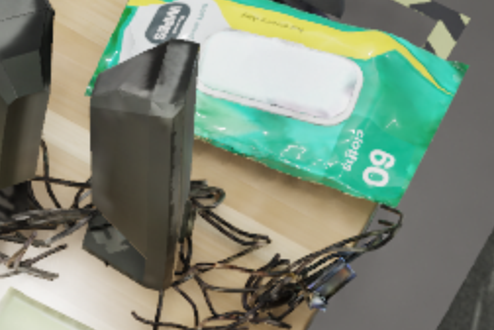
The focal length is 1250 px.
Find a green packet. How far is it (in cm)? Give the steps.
Location: (363, 138)
Edge pixels: (120, 19), (431, 139)
Size in pixels = √((431 − 120)² + (139 − 19)²) = 333 px
Physical size ≈ 24.5 cm
Distance from the camera = focal length × physical size ÷ size in pixels = 1250 × 24.5 ÷ 333 = 92.0 cm
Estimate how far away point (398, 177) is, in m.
0.86
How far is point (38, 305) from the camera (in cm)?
62.1
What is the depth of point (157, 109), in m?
0.70
